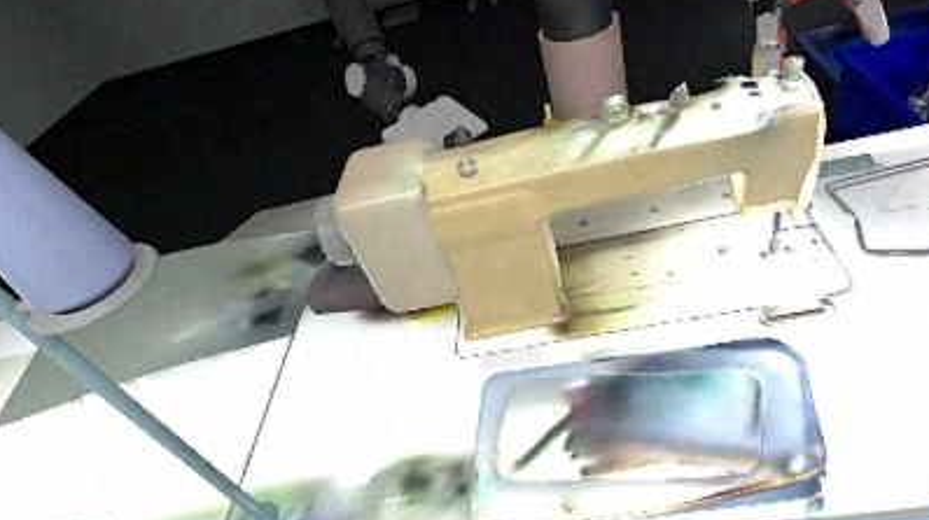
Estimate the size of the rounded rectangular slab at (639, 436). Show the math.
Actual size: about 33.3 cm
Edges: (474, 464), (816, 407)
Size in pixels = sqrt((816 - 474)^2 + (464 - 407)^2) = 347 px
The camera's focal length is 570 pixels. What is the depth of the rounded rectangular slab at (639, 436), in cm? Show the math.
Depth = focal length * actual size / size in pixels = 570 * 33.3 / 347 = 54.7 cm
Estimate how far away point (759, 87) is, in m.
0.566
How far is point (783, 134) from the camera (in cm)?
55.3
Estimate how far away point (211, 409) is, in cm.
75.9
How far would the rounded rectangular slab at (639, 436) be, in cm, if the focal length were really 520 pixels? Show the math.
Depth = focal length * actual size / size in pixels = 520 * 33.3 / 347 = 49.9 cm
